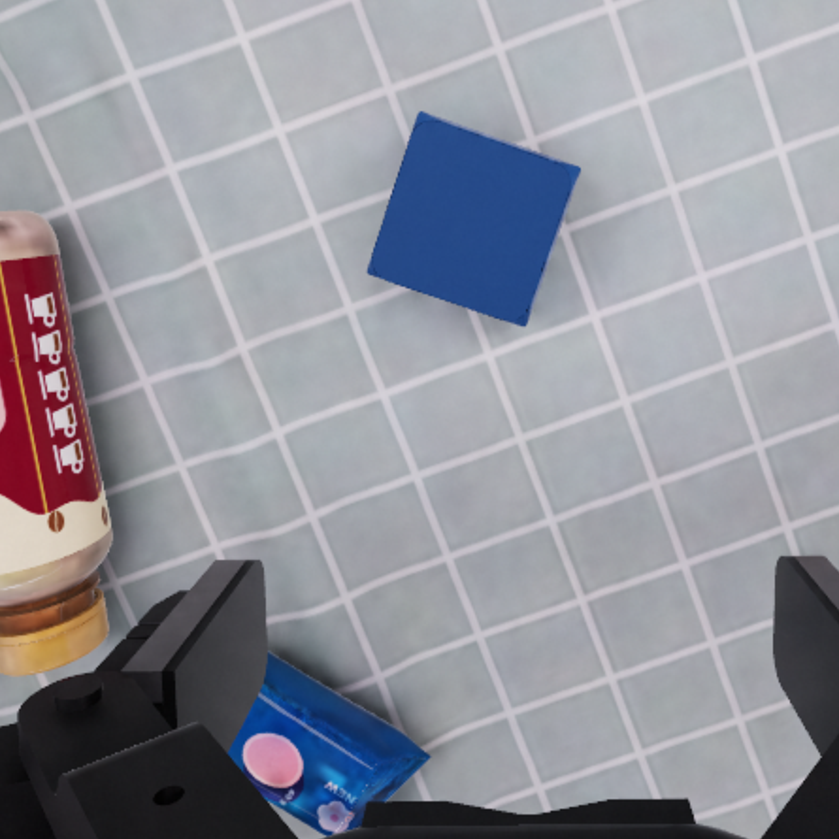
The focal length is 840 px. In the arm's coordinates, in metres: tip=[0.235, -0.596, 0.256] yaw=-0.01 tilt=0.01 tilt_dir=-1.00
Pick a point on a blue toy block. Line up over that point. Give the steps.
Blue toy block: pixel (493, 246)
Spot straight below the gripper: (511, 369)
Offset right in the image ≈ -0.007 m
Offset up in the image ≈ 0.054 m
Image right, in the arm's axes = (cos(yaw), sin(yaw)) = (cos(-0.01), sin(-0.01)) = (1.000, -0.010)
Image up, in the arm's axes = (-sin(yaw), cos(yaw)) = (0.010, 1.000)
Move = offset right × image right + offset up × image up = -0.007 × (1.000, -0.010) + 0.054 × (0.010, 1.000) = (-0.006, 0.054) m
New position = tip + move = (0.235, -0.596) + (-0.006, 0.054) = (0.229, -0.542) m
Distance to move = √((-0.006)² + 0.054²) = 0.054 m
Lined up before moving (within 0.02 m)? 0.054 ≥ 0.02, so no
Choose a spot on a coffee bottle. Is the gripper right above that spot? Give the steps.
Coffee bottle: pixel (40, 555)
Spot straight below the gripper: (511, 369)
Offset right in the image ≈ -0.171 m
Offset up in the image ≈ -0.058 m
Image right, in the arm's axes = (cos(yaw), sin(yaw)) = (cos(-0.01), sin(-0.01)) = (1.000, -0.010)
Image up, in the arm's axes = (-sin(yaw), cos(yaw)) = (0.010, 1.000)
Move = offset right × image right + offset up × image up = -0.171 × (1.000, -0.010) + (-0.058) × (0.010, 1.000) = (-0.172, -0.056) m
New position = tip + move = (0.235, -0.596) + (-0.172, -0.056) = (0.063, -0.652) m
Distance to move = √((-0.172)² + (-0.056)²) = 0.181 m
Lined up (within 0.02 m)? 0.181 ≥ 0.02, so no
